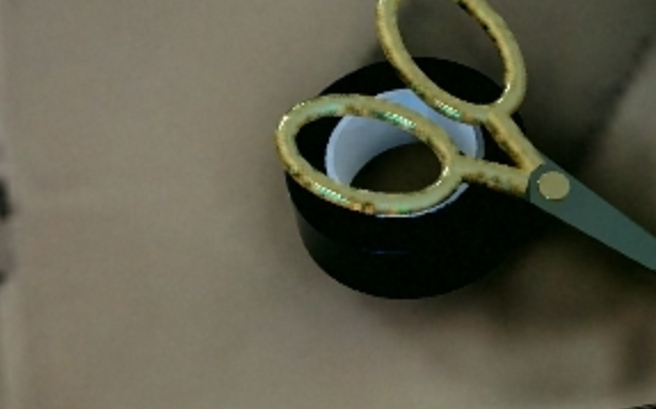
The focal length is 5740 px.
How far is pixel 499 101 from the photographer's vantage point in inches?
49.53

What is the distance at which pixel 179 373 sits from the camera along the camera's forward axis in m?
1.26

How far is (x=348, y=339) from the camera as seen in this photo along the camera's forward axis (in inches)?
49.58

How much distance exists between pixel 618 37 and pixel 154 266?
0.12 m

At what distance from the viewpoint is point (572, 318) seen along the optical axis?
4.111 ft

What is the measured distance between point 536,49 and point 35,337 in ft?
0.43

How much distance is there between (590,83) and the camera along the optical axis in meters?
1.29

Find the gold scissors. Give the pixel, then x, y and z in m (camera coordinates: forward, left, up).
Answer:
[554,202], at (1.249, -0.049, 0.001)

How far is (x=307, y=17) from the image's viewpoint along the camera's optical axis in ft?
4.31

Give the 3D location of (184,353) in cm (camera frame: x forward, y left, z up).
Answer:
(126.4, 3.2, -3.3)

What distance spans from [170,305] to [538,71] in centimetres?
10.0

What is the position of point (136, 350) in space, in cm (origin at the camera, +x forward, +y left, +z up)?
(126.6, 4.2, -3.2)

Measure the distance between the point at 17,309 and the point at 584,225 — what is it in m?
0.13

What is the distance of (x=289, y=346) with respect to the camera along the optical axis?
4.136 ft

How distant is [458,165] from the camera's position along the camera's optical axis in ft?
4.10
